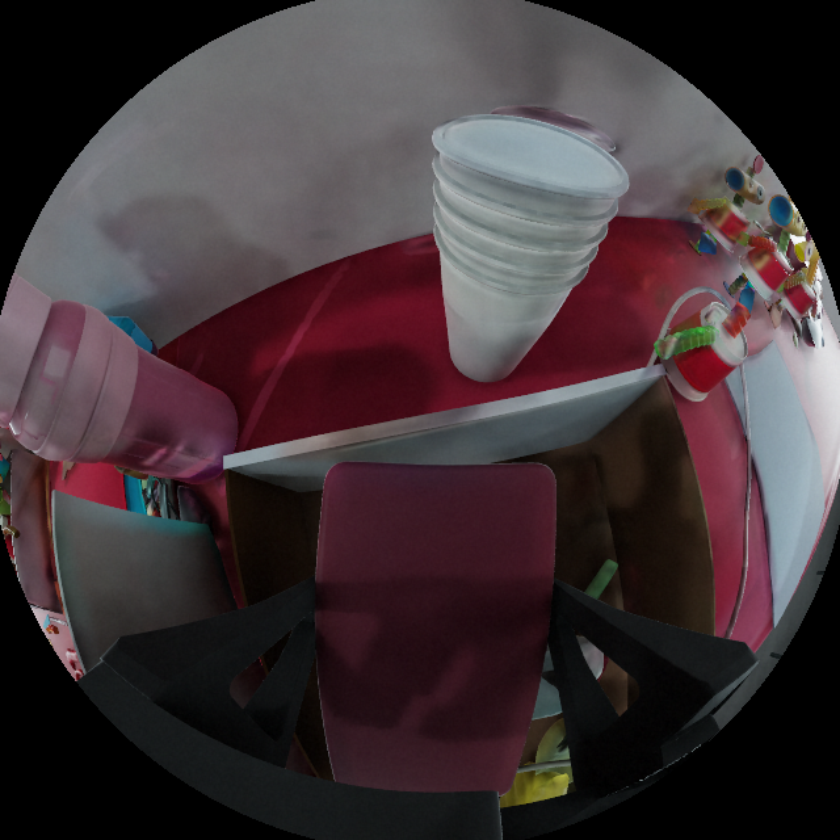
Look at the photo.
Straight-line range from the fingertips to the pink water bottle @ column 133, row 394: 18 centimetres.
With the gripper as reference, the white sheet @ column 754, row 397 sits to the right.
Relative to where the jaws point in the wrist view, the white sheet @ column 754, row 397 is 7 centimetres up.
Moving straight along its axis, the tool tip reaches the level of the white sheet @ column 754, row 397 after 14 centimetres.
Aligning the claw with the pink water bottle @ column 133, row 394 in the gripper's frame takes 17 centimetres left and 7 centimetres up.
